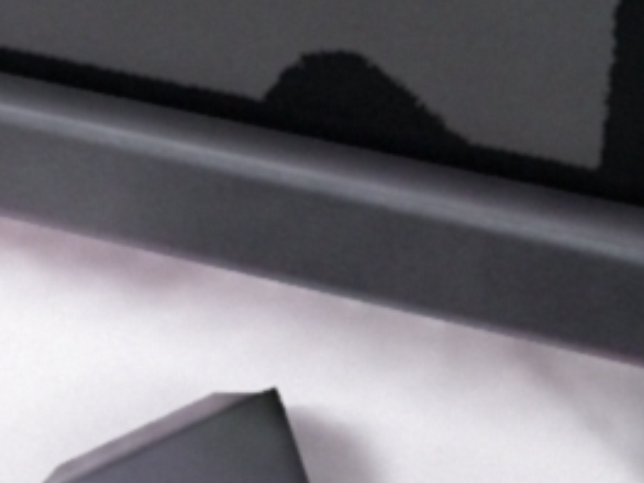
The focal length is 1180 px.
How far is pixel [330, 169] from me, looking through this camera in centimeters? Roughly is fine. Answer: About 11 cm.
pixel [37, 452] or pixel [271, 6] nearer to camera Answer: Pixel [271, 6].
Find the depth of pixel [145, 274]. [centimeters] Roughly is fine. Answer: About 22 cm.
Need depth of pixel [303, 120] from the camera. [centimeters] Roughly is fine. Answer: About 11 cm.
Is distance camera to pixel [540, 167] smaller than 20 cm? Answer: Yes.
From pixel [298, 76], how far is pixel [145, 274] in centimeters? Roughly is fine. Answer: About 13 cm.
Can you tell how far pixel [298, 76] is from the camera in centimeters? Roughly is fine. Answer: About 11 cm.
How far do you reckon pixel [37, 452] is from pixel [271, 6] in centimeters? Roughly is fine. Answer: About 12 cm.
